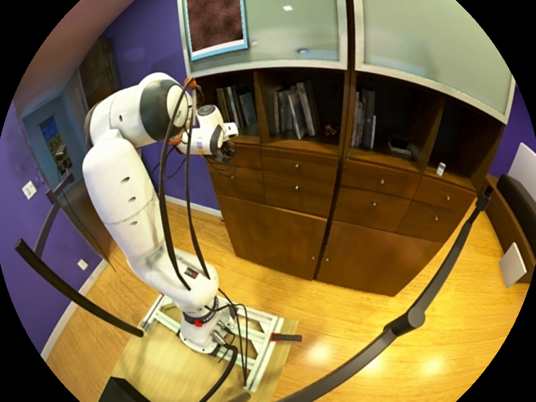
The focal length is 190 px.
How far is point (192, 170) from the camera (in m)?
1.75
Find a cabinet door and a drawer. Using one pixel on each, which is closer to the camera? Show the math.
Cabinet door: pixel (294, 249), depth ≈ 121.0 cm
Drawer: pixel (289, 188), depth ≈ 92.2 cm
Depths: 92.2 < 121.0
Closer to the camera: drawer
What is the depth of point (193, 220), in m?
2.05
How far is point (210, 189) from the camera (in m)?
1.82
